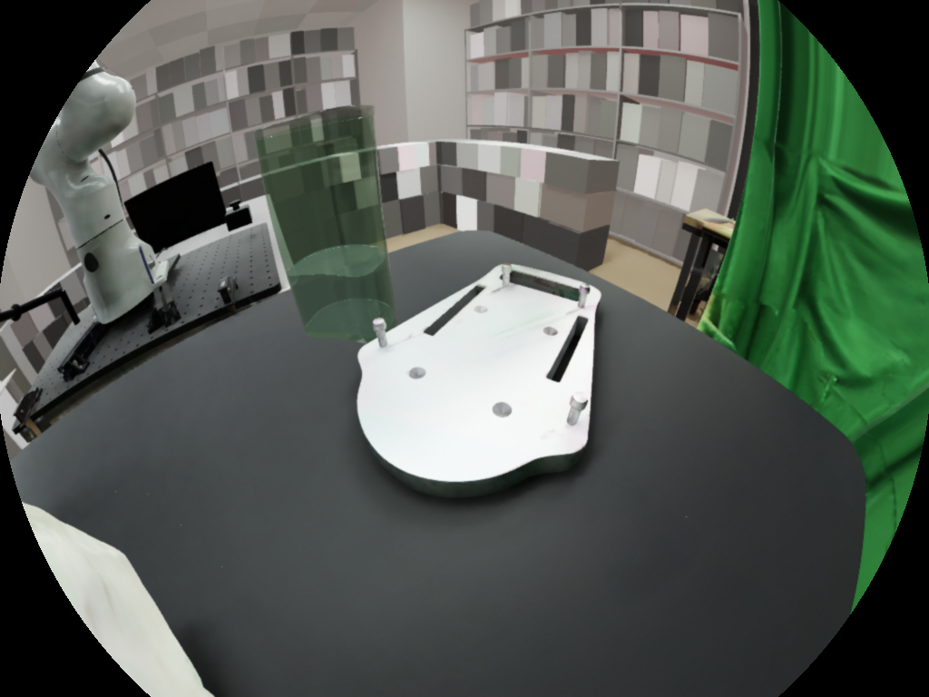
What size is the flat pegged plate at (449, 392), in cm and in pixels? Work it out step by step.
Physical span ≈ 17.4 cm
Edges: (361, 369), (591, 390)
Span in the image = √((591 − 361)² + (390 − 369)²) = 231 px
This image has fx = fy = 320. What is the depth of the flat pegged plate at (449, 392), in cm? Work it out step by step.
Depth = focal length × physical span / span in the image = 320 × 17.4 / 231 = 24.1 cm
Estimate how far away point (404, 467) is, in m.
0.18
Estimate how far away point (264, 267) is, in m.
0.46
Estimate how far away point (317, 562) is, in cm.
14.7
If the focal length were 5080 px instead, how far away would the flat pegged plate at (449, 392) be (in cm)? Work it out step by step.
Depth = focal length × physical span / span in the image = 5080 × 17.4 / 231 = 382.6 cm
